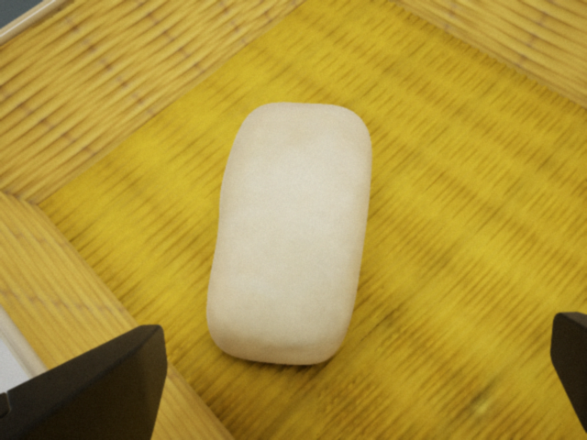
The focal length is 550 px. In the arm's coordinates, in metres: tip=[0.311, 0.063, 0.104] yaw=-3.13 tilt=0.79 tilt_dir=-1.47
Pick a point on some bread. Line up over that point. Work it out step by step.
Bread: pixel (272, 203)
Spot straight below the gripper: (365, 430)
Gap right in the picture ≈ -0.028 m
Gap up in the picture ≈ 0.076 m
Picture right, in the arm's axes = (cos(yaw), sin(yaw)) = (cos(-3.13), sin(-3.13)) = (-1.000, -0.012)
Picture up, in the arm's axes = (-sin(yaw), cos(yaw)) = (0.012, -1.000)
Move = gap right · picture right + gap up · picture up = -0.028 · (-1.000, -0.012) + 0.076 · (0.012, -1.000) = (0.029, -0.076) m
Goal = tip + move = (0.311, 0.063) + (0.029, -0.076) = (0.340, -0.013) m
Distance to move = √(0.029² + (-0.076)²) = 0.081 m
Lined up before the move (within 0.02 m)? 0.081 ≥ 0.02, so no
